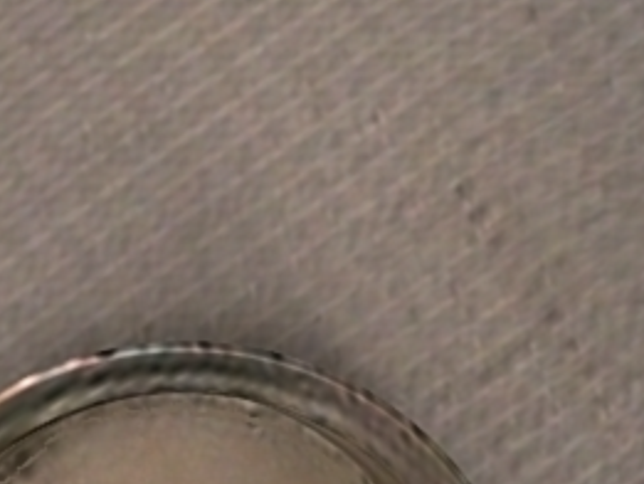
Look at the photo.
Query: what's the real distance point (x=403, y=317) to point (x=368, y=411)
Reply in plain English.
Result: Measured in 3D, the distance from point (x=403, y=317) to point (x=368, y=411) is 1.9 inches.
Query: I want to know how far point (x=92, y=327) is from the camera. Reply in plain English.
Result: The camera sees point (x=92, y=327) at a depth of 5.8 inches.
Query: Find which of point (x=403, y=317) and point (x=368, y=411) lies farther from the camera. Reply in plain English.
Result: Between point (x=403, y=317) and point (x=368, y=411), the greater distance from the camera belongs to point (x=403, y=317).
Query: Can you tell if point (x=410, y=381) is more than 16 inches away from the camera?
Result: No
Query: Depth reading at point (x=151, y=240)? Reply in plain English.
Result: Along the camera's viewing axis, point (x=151, y=240) is 6.0 inches out.
